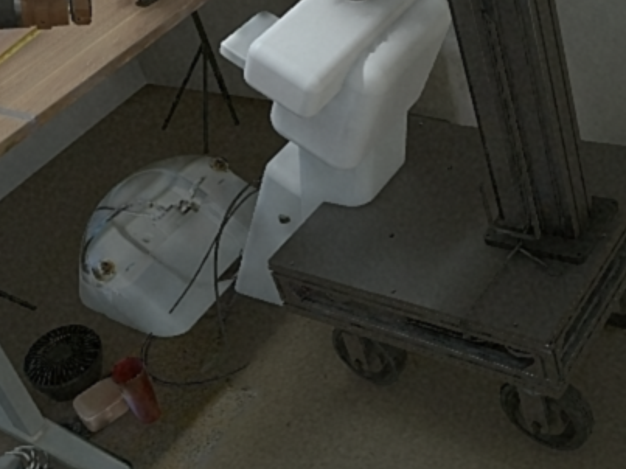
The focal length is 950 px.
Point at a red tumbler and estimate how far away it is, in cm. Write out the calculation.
Location: (139, 382)
Edge pixels: (120, 360), (158, 417)
Span in the image = sqrt((158 - 120)^2 + (417 - 360)^2) = 69 px
True span ≈ 16.2 cm
Distance from the camera = focal length * true span / span in the image = 950 * 16.2 / 69 = 223.0 cm
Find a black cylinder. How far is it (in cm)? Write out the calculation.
Location: (75, 357)
Edge pixels: (31, 386), (99, 338)
Span in the image = sqrt((99 - 31)^2 + (386 - 338)^2) = 83 px
True span ≈ 20.2 cm
Distance from the camera = focal length * true span / span in the image = 950 * 20.2 / 83 = 231.2 cm
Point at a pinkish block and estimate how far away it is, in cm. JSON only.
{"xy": [98, 396], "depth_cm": 229.6}
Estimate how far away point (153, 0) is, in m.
2.060
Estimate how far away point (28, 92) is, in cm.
186.7
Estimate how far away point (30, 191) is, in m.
3.409
